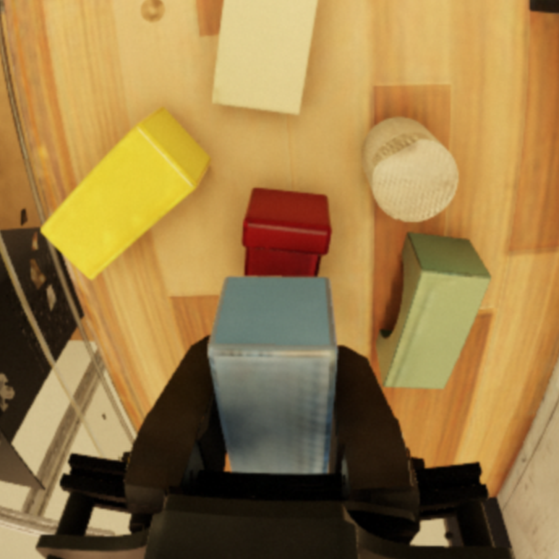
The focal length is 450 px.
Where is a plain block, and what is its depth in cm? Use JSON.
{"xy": [279, 42], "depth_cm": 13.5}
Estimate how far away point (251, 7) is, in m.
0.130
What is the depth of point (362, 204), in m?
0.176
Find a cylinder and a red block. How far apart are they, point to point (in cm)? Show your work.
Cylinder: pixel (401, 175), depth ≈ 13.8 cm
Red block: pixel (273, 216), depth ≈ 15.0 cm
Gap in the image plane ≈ 4.2 cm
Depth gap = 15.0 - 13.8 = 1.2 cm
Distance = √(gap in the image plane² + depth gap²) = √(4.2² + 1.2²) = 4.4 cm
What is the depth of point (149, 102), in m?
0.157
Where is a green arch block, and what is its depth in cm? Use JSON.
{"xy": [430, 358], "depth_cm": 17.3}
